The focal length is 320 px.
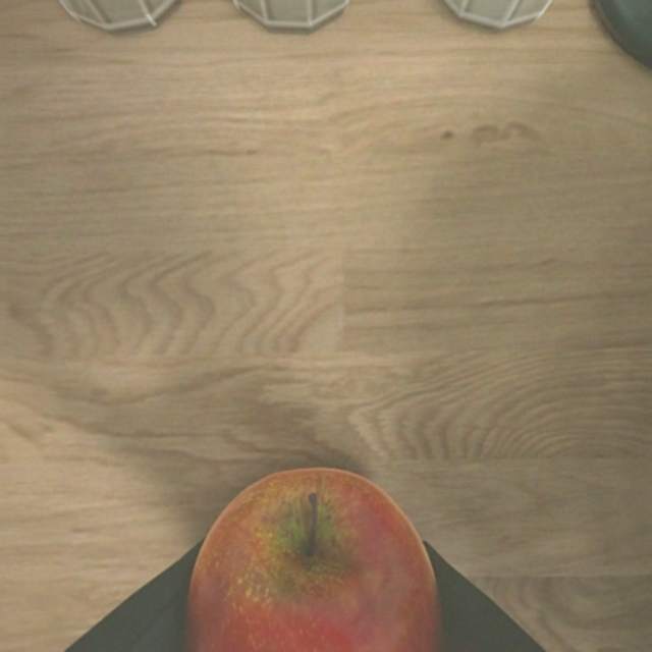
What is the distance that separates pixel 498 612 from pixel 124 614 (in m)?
0.100

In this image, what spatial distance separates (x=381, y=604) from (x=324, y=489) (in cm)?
3.6

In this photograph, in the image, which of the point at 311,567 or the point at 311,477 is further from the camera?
the point at 311,477

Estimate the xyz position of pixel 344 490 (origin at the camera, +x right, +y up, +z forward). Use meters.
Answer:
(0.006, -0.056, 0.109)

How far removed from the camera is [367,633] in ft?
0.249

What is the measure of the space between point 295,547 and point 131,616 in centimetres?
4.5

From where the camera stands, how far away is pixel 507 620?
84 millimetres

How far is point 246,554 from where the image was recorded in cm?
8.7

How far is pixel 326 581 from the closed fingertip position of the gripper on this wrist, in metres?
0.044

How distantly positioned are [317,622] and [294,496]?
36mm

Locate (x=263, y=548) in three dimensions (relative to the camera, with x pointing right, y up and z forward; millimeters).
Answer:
(-18, -63, 91)

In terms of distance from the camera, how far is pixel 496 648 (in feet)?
0.250

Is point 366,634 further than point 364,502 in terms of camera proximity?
No

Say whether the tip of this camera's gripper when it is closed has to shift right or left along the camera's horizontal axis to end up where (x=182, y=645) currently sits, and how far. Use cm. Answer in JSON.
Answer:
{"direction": "left", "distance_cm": 3.8}

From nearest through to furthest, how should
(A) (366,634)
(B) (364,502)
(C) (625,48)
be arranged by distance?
(A) (366,634) < (B) (364,502) < (C) (625,48)

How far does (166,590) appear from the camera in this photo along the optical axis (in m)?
0.093

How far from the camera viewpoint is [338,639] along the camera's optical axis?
0.074 metres

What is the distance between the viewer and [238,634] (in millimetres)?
77

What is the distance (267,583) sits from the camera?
0.267ft

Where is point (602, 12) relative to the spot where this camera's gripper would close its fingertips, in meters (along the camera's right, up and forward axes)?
(0.154, 0.261, 0.052)

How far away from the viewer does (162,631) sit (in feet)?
0.279

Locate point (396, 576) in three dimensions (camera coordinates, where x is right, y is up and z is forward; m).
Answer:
(0.019, -0.068, 0.087)

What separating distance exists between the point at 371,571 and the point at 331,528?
18 mm

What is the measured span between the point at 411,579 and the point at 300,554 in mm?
32

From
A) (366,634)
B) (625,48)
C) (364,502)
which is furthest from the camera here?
(625,48)

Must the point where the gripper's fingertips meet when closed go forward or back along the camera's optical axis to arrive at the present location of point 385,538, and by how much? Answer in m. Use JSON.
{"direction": "back", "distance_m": 0.027}

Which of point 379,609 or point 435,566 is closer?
point 379,609
